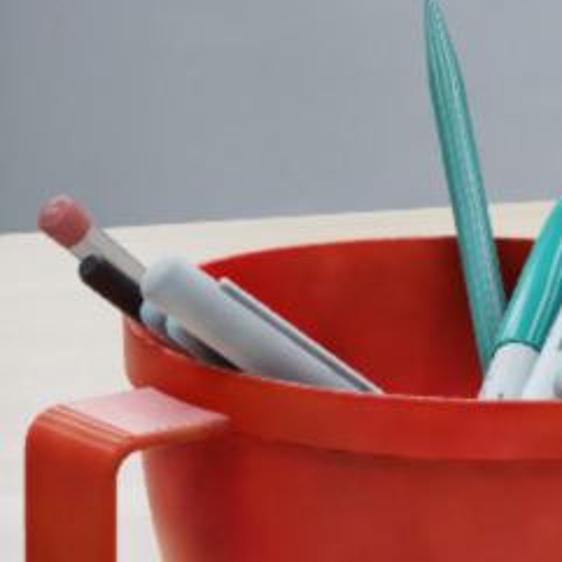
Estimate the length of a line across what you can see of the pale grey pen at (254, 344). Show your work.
Physical span ≈ 1.1 cm
Edge pixels: (239, 366), (276, 315)
Span in the image = sqrt((276 - 239)^2 + (366 - 315)^2) = 63 px
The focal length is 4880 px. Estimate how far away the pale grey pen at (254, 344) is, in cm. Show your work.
Distance = focal length * physical span / span in the image = 4880 * 1.1 / 63 = 85.2 cm
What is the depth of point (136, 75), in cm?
244.2
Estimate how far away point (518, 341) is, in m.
0.98
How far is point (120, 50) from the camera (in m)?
2.44
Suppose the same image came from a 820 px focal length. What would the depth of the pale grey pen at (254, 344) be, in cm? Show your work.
Distance = focal length * physical span / span in the image = 820 * 1.1 / 63 = 14.3 cm
